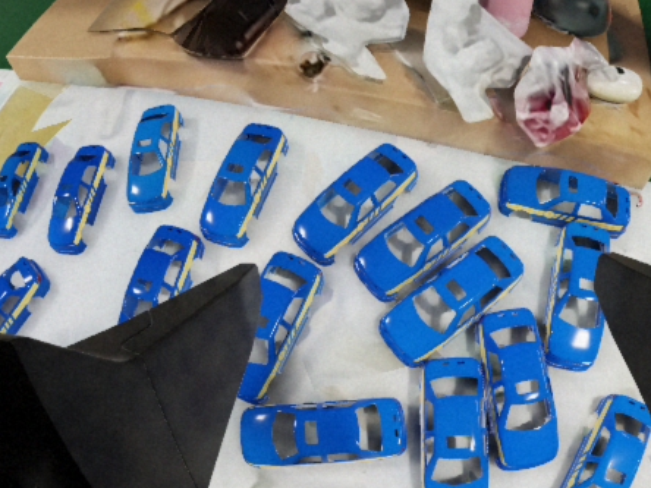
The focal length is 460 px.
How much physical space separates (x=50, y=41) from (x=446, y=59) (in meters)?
0.591

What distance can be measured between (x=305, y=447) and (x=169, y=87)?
443 mm

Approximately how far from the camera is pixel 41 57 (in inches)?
21.96

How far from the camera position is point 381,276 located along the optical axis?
374mm

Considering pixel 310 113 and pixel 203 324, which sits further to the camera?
pixel 310 113

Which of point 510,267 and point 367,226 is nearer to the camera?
point 510,267

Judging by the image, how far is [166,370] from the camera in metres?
0.069

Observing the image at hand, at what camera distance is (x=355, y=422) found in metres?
0.311

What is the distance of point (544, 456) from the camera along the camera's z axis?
0.957ft

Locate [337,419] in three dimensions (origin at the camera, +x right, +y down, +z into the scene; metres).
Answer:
(0.007, 0.127, 0.313)

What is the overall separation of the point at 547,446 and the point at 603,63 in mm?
348

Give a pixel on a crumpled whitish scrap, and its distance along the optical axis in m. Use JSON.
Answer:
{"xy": [472, 57], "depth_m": 0.371}

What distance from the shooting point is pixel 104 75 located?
1.793 feet

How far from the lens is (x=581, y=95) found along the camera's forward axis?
1.160ft

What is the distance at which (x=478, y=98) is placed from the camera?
0.373 meters

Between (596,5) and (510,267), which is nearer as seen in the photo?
(510,267)

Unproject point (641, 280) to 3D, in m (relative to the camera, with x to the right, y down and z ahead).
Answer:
(0.067, 0.009, 0.081)

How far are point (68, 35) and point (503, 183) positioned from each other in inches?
25.17
